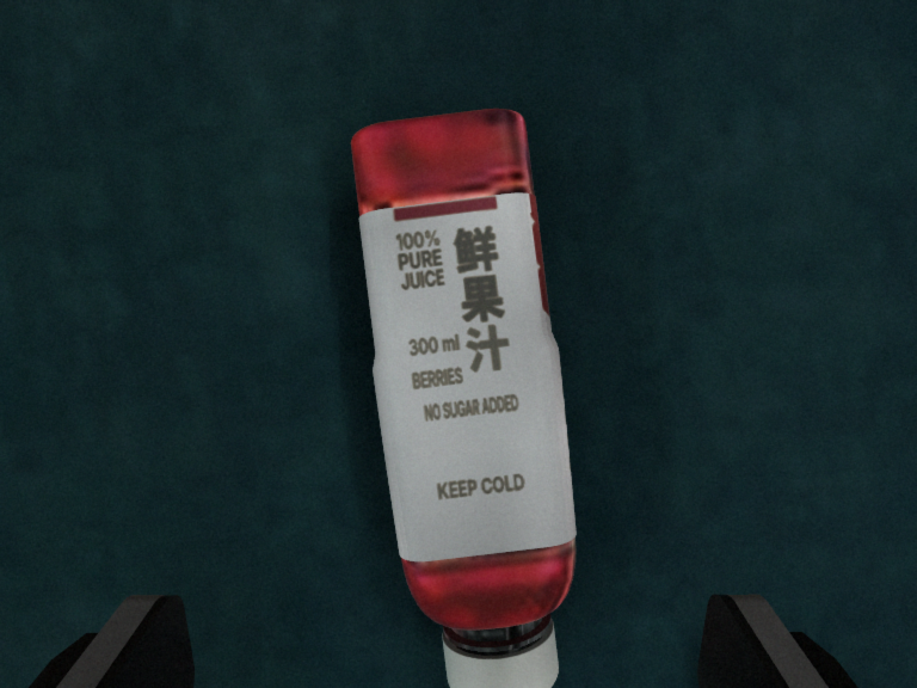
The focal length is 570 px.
distance from fingertips to the bottle at (497,582)	7.9 cm.
nearer to end effector point (417,6) vs point (502,479)	Point (502,479).
wrist-cam vertical offset from the tool axis to point (806,188)	6.7 cm up.
end effector lateral offset to point (806,188)	14.1 cm to the right.
forward distance from fingertips along the gripper's axis to point (806,188)	15.5 cm.
